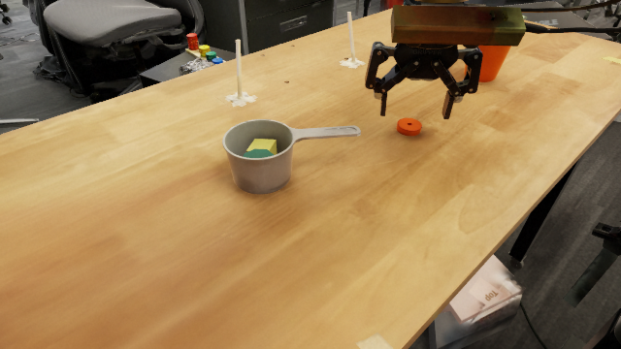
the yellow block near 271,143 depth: 19.3 inches
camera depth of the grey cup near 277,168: 17.6 inches
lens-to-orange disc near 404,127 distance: 22.5 inches
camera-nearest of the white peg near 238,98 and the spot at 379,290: the spot at 379,290
